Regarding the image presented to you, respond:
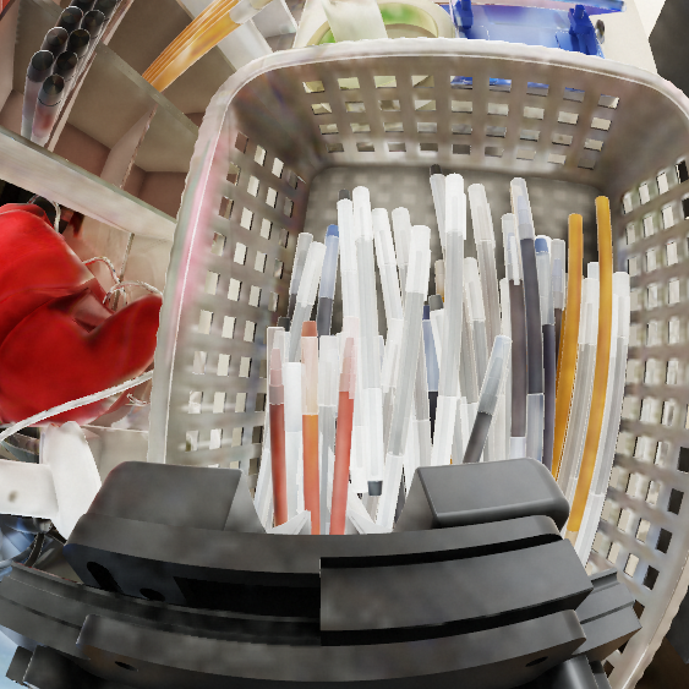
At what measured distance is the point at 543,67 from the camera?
0.115 meters

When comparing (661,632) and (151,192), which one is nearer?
(661,632)

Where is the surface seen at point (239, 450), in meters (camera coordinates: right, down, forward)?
(-0.050, 0.051, 0.178)

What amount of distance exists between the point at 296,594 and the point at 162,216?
7.15 inches

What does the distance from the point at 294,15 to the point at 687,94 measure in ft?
1.230

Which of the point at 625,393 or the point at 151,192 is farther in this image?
the point at 151,192

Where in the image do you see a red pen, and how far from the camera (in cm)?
(307, 379), 16.4 cm

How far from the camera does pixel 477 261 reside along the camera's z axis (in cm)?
18.3

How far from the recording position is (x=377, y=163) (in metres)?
0.196

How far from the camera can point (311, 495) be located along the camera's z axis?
6.27 inches

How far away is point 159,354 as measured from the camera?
5.56 inches

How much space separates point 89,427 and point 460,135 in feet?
0.931

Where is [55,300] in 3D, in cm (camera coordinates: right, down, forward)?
(-16.7, -2.5, 18.3)

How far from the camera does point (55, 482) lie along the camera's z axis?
15.2 centimetres

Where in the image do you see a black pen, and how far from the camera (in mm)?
[471, 453], 148 mm

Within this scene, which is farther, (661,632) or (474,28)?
(474,28)

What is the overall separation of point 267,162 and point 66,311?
0.459 ft

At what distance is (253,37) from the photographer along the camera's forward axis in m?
0.181

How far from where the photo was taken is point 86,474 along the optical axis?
141 millimetres
